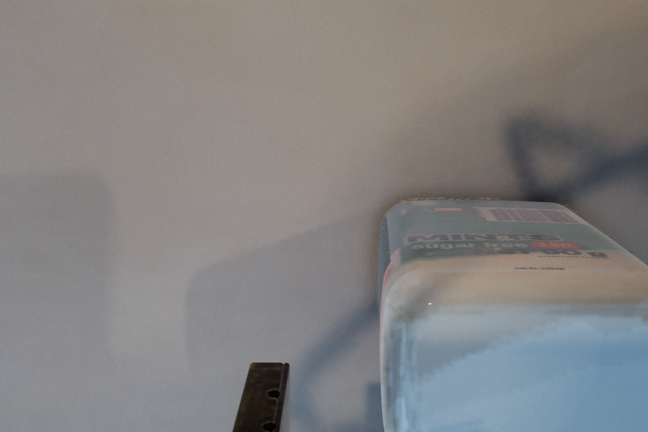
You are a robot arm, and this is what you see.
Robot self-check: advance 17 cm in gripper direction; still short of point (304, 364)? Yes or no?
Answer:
No
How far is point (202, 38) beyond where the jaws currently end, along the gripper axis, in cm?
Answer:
Estimated 9.3 cm.
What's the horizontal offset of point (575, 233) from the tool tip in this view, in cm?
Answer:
Something like 2.3 cm right.
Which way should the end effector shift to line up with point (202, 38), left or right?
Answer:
My answer: left.
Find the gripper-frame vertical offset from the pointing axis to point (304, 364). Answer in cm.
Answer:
It's 3.5 cm down in the gripper's frame.
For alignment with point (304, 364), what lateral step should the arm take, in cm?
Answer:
4.2 cm left, more or less.
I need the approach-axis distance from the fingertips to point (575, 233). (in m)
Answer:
0.034 m ahead.
